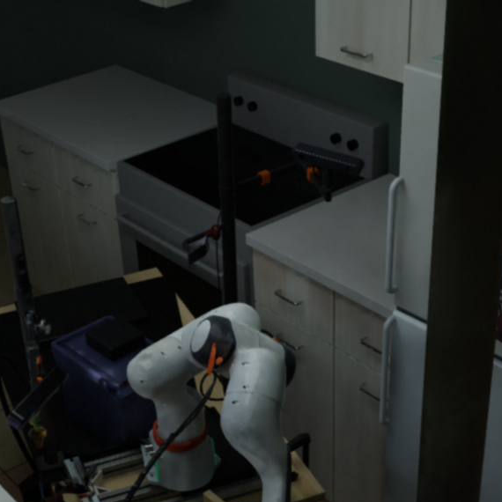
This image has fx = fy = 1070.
(1) gripper aperture needed for the black box at pixel column 116, row 336?
Solution: 0.12 m.
(2) In this picture, how far from the camera is the black box at pixel column 116, row 336?
Solution: 2.71 m.
